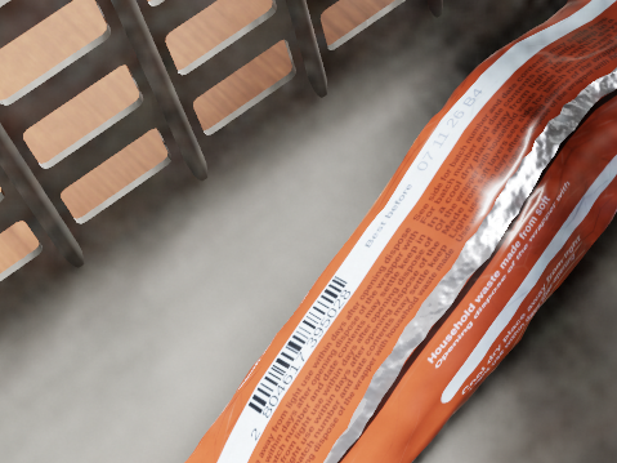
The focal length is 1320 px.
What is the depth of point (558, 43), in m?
0.317
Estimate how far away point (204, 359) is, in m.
0.312
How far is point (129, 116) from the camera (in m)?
0.292
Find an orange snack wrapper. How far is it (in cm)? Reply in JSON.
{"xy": [309, 444], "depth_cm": 28.4}
